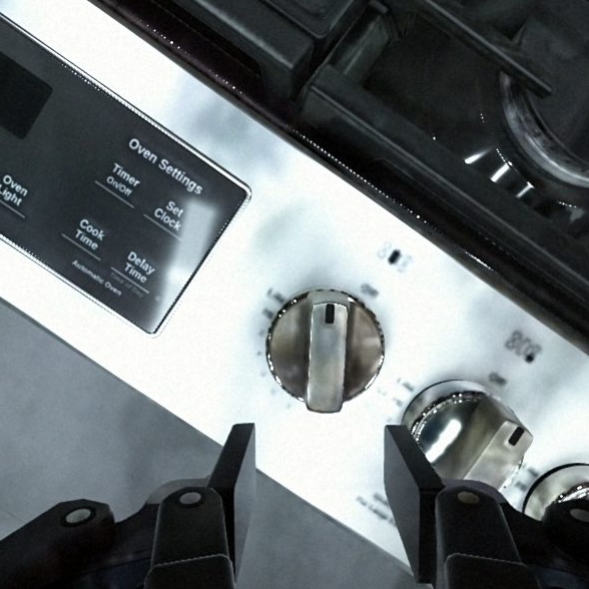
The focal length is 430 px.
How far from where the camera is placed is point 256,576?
3.371 feet

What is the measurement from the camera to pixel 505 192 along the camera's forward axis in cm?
16.8

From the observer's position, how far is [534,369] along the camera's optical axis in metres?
0.190

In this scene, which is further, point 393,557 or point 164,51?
point 393,557

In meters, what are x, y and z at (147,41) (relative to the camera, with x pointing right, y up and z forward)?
(-0.061, 0.106, 0.179)

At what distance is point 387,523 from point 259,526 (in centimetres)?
95.9

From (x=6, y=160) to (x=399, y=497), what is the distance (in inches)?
7.90

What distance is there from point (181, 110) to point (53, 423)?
104.1cm

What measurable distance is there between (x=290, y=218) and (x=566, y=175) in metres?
0.156

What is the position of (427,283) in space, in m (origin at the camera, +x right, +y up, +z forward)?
(0.058, 0.005, 0.187)

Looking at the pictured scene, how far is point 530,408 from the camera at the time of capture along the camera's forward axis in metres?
0.193

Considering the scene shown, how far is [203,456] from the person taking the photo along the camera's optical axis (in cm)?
104.4

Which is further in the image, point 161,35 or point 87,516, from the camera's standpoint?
point 161,35

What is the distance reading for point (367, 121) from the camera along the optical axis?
0.537ft

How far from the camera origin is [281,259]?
7.42 inches

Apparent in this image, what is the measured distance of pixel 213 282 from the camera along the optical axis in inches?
7.52
